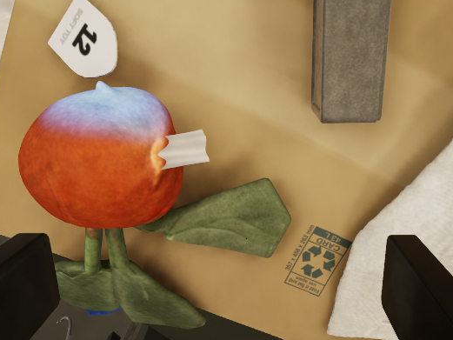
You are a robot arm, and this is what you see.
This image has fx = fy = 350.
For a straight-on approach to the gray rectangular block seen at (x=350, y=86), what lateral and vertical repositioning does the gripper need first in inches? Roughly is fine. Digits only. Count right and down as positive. (+2, -2)
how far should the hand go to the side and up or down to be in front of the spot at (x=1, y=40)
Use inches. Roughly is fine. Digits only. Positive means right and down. (-11, -3)
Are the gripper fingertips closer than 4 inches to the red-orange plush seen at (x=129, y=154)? yes
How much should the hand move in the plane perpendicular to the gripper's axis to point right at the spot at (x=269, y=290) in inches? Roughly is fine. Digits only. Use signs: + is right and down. (+1, +4)
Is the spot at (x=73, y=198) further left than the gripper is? yes
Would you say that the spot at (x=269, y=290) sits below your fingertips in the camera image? yes
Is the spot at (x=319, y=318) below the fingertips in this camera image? yes
